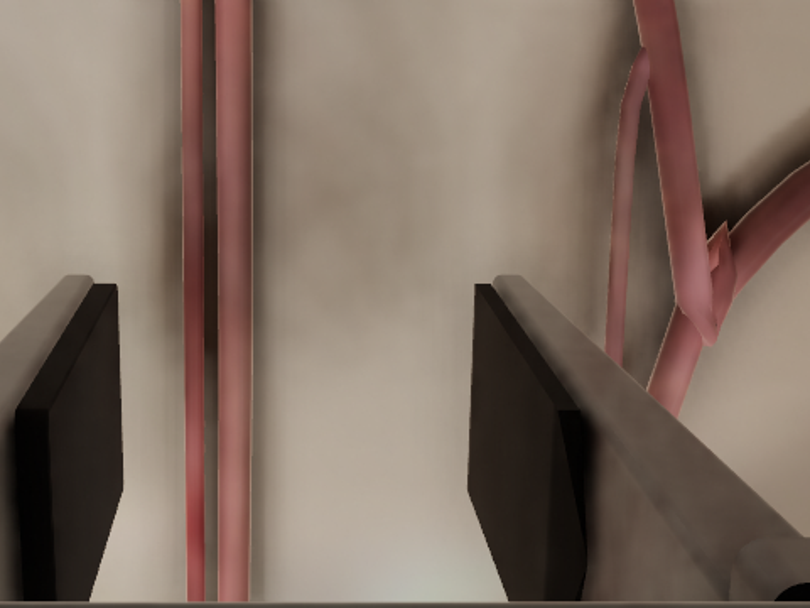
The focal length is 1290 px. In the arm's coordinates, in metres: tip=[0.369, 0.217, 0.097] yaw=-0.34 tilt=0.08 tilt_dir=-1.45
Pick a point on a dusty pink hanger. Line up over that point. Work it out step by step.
Dusty pink hanger: pixel (775, 218)
Where the gripper would land: (287, 338)
Gap right in the picture ~ 0.066 m
Gap up in the picture ~ 0.019 m
Picture right, in the arm's axes = (cos(yaw), sin(yaw)) = (cos(-0.34), sin(-0.34)) = (0.943, -0.333)
Picture up, in the arm's axes = (-sin(yaw), cos(yaw)) = (0.333, 0.943)
Move = gap right * picture right + gap up * picture up = 0.066 * (0.943, -0.333) + 0.019 * (0.333, 0.943) = (0.069, -0.004) m
Goal = tip + move = (0.369, 0.217) + (0.069, -0.004) = (0.438, 0.213) m
Length of the move = sqrt(0.069**2 + (-0.004)**2) = 0.069 m
Lined up to begin with (within 0.02 m)? 0.069 >= 0.02, so no
